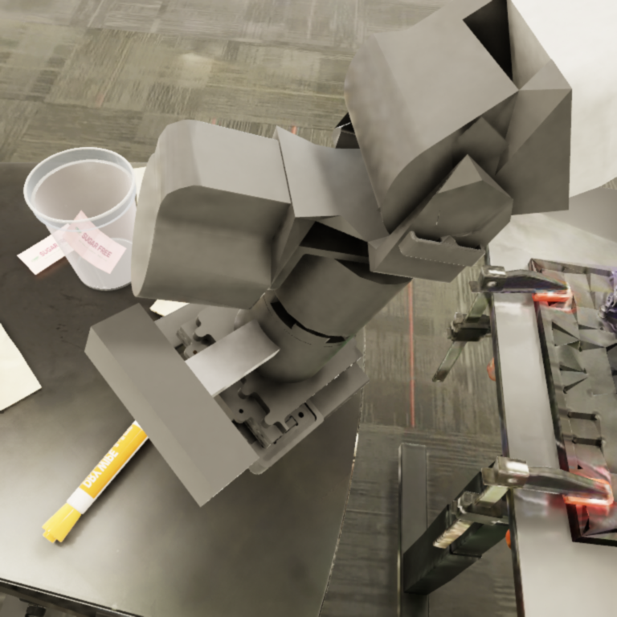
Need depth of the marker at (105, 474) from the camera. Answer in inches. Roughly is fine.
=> 18 inches.
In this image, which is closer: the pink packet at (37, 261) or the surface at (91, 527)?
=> The surface at (91, 527).
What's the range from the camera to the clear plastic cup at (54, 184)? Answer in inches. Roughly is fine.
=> 21 inches.
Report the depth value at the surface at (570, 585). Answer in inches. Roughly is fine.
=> 18 inches.
